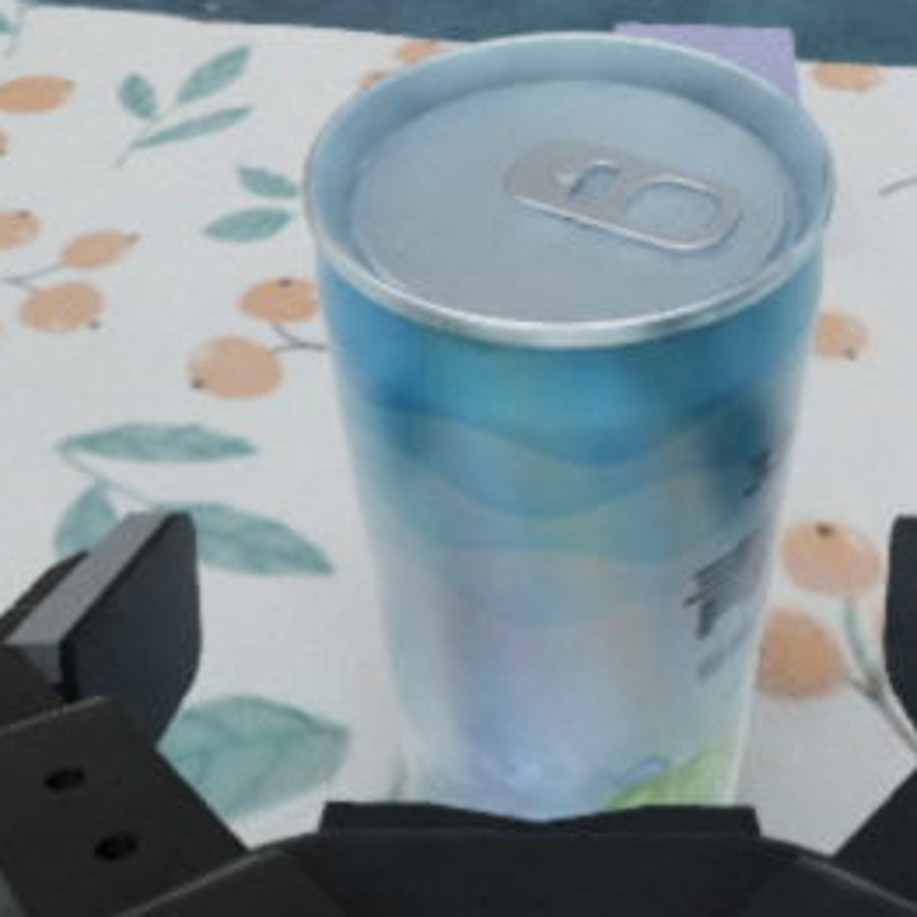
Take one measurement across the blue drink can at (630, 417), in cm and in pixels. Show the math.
Real size ≈ 4.9 cm
Edge pixels: (346, 442), (800, 403)
Size in pixels = √((800 - 346)² + (442 - 403)²) = 456 px
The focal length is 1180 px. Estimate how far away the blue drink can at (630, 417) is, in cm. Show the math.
Depth = focal length × real size / size in pixels = 1180 × 4.9 / 456 = 12.7 cm
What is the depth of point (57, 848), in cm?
7.0
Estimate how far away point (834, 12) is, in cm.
45.9
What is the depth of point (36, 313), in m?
0.338
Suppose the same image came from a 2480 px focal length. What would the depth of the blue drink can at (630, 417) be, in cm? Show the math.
Depth = focal length × real size / size in pixels = 2480 × 4.9 / 456 = 26.6 cm
